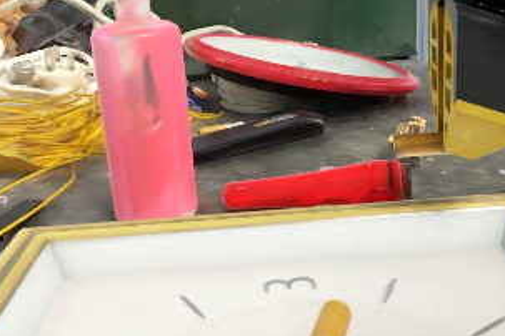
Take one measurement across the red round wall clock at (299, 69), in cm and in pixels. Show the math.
True span ~ 24.0 cm
Edge pixels: (186, 51), (416, 89)
Span in pixels = sqrt((416 - 186)**2 + (89 - 51)**2) = 233 px
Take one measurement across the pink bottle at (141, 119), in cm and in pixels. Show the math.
True span ~ 5.2 cm
Edge pixels: (101, 123), (188, 115)
Span in pixels = sqrt((188 - 101)**2 + (123 - 115)**2) = 87 px
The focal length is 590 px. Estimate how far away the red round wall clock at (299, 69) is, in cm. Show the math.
Depth = focal length * true span / span in pixels = 590 * 24.0 / 233 = 60.8 cm
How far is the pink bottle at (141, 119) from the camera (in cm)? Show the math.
Depth = focal length * true span / span in pixels = 590 * 5.2 / 87 = 35.3 cm
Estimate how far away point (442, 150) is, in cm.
26.6
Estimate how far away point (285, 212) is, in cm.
28.8
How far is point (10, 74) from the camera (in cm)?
52.1
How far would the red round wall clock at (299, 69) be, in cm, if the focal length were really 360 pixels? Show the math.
Depth = focal length * true span / span in pixels = 360 * 24.0 / 233 = 37.1 cm
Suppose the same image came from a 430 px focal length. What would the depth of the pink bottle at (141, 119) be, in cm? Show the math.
Depth = focal length * true span / span in pixels = 430 * 5.2 / 87 = 25.7 cm
